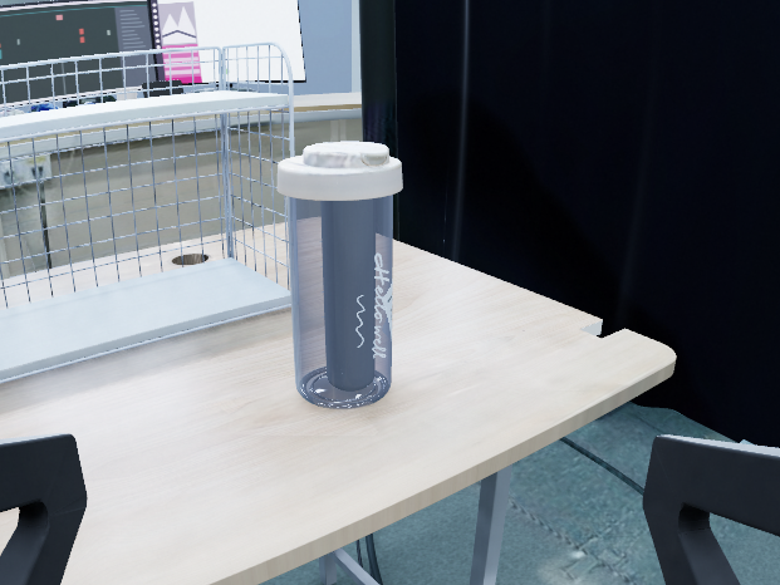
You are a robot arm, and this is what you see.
Prompt: The lidded bottle length, in cm?
Response: 18.1 cm

Prompt: Grasp planning: width of the lidded bottle, in cm?
Response: 6.9 cm

Prompt: Along the viewing direction, how far away is the lidded bottle, in cm?
Response: 41.9 cm

